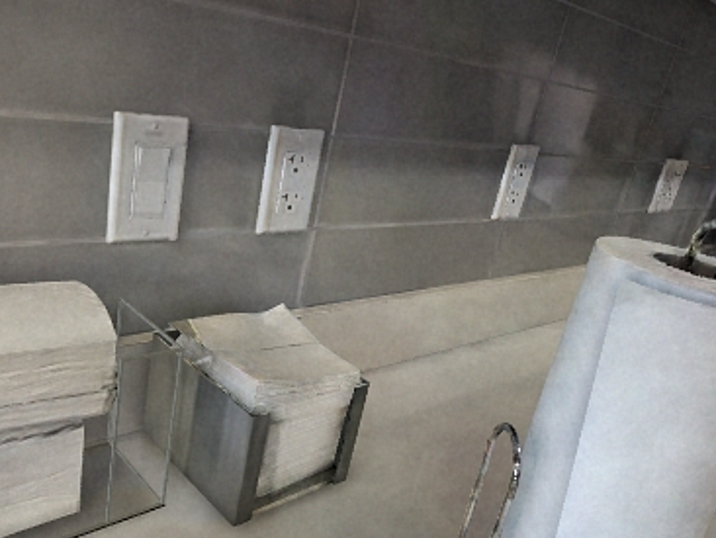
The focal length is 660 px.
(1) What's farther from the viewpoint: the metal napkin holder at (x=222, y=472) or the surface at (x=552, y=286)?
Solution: The surface at (x=552, y=286)
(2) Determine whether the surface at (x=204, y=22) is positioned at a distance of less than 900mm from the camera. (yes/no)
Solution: Yes
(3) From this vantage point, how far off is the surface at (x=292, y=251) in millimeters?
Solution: 739mm
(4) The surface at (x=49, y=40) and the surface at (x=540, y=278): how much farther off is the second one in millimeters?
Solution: 669mm
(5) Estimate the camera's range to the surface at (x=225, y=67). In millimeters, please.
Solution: 598mm
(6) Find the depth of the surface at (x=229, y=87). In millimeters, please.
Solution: 608mm
